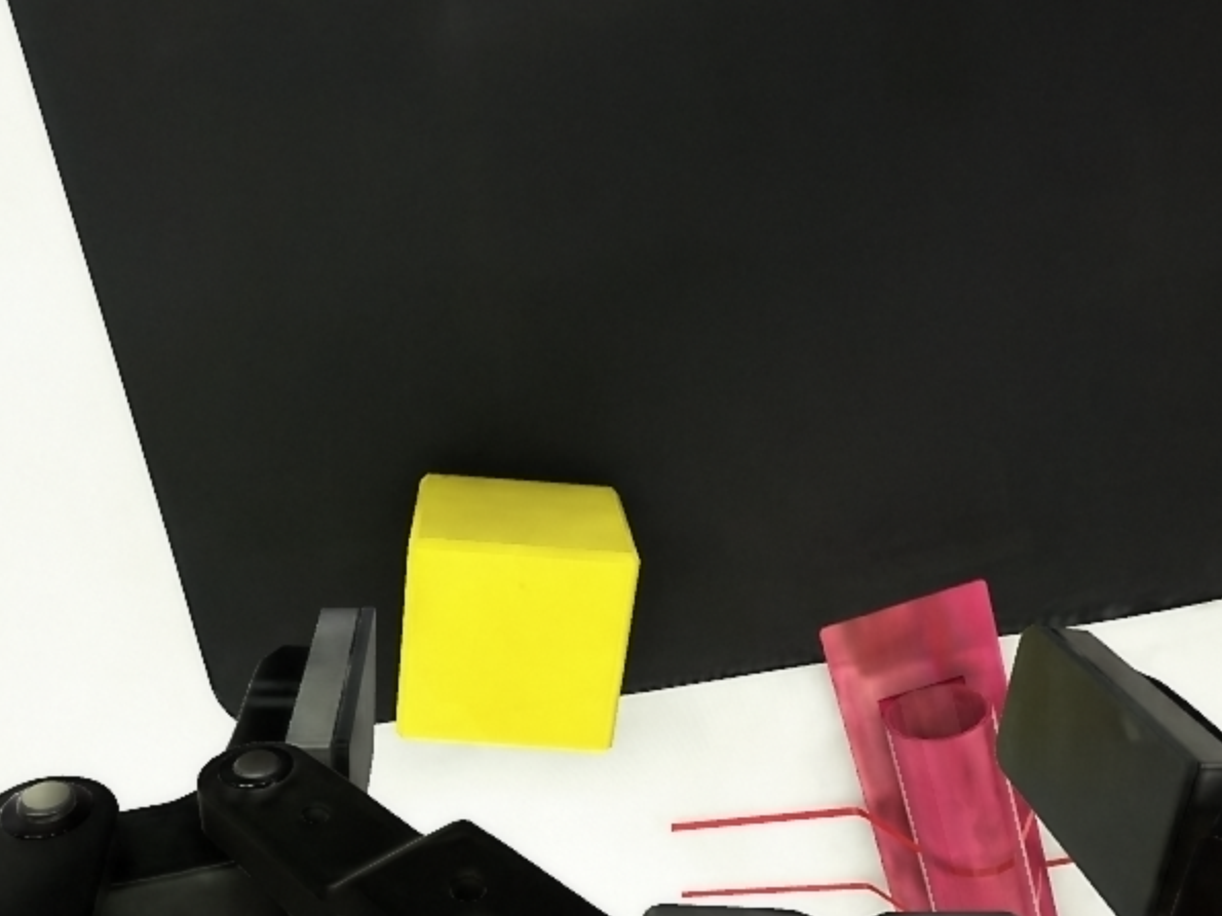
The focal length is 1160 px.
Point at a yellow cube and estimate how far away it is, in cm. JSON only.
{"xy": [514, 672], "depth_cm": 25.7}
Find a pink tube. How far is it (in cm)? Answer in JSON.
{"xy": [917, 705], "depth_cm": 31.4}
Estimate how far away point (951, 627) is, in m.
0.306
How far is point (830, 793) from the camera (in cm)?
33.0
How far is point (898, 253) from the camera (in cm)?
27.1
